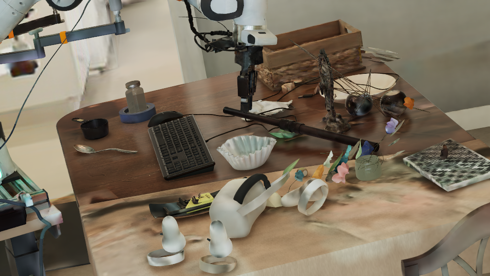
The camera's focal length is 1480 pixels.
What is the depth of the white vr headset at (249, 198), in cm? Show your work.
Actual size ~ 10.7 cm
Edge pixels: (227, 182), (264, 208)
Size in pixels = sqrt((264 - 227)**2 + (208 - 182)**2) = 45 px
Depth = focal length * actual size / size in pixels = 1480 * 10.7 / 45 = 351.9 cm
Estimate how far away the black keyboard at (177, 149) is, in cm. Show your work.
Actual size ~ 15.6 cm
Edge pixels: (156, 156), (208, 140)
Size in pixels = sqrt((208 - 156)**2 + (156 - 140)**2) = 54 px
Depth = focal length * actual size / size in pixels = 1480 * 15.6 / 54 = 427.6 cm
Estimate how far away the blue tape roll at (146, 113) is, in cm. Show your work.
Actual size ~ 10.8 cm
Edge pixels: (120, 117), (155, 110)
Size in pixels = sqrt((155 - 120)**2 + (117 - 110)**2) = 36 px
Depth = focal length * actual size / size in pixels = 1480 * 10.8 / 36 = 444.0 cm
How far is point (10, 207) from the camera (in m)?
3.708
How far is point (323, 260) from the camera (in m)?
3.242
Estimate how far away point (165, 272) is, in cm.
329.5
